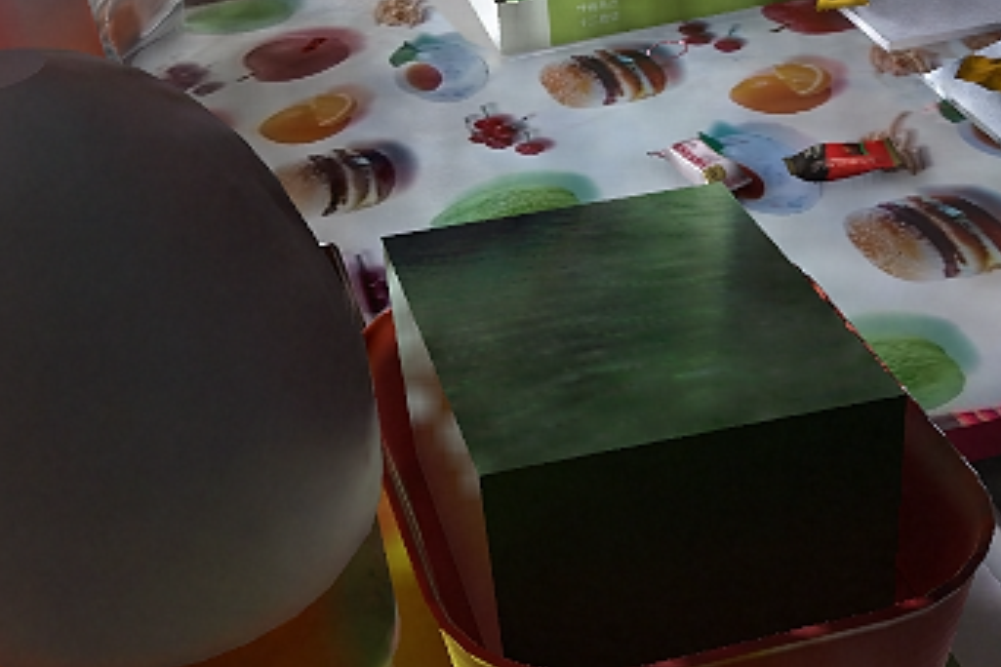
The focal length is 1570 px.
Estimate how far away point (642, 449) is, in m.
0.444
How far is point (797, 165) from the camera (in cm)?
97.3
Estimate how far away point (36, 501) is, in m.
0.318
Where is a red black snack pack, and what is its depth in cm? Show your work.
Position in the image: (815, 168)
Opposite edges: (787, 167), (895, 154)
Span in the image = √((895 - 787)² + (167 - 154)²) = 109 px
Physical span ≈ 6.6 cm
Distance from the camera = focal length · physical span / span in the image = 1570 · 6.6 / 109 = 95.1 cm
